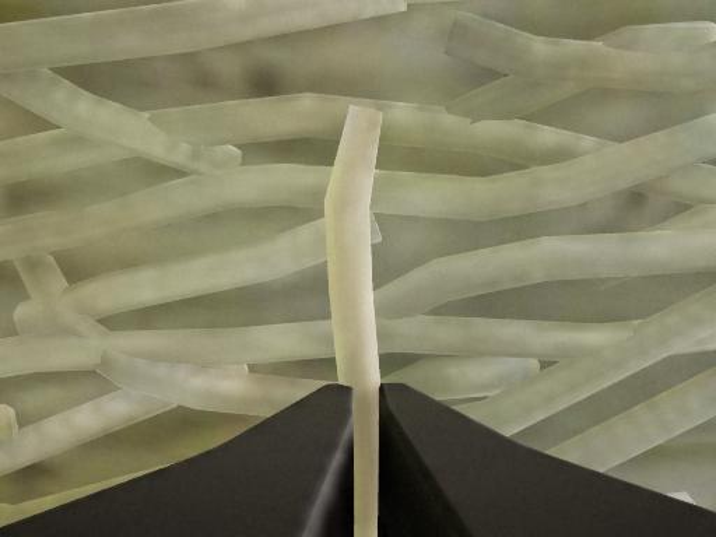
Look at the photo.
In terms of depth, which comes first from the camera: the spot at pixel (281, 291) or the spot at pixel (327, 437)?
the spot at pixel (327, 437)

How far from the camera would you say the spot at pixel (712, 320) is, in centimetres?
8.5 cm

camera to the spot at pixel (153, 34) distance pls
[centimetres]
7.3 cm

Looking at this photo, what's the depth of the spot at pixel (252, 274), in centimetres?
8.9 cm

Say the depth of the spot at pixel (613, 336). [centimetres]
8.4 cm

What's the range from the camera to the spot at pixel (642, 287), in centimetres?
8.9 cm

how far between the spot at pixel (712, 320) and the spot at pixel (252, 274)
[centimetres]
4.9 cm

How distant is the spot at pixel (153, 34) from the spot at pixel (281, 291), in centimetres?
3.1 cm

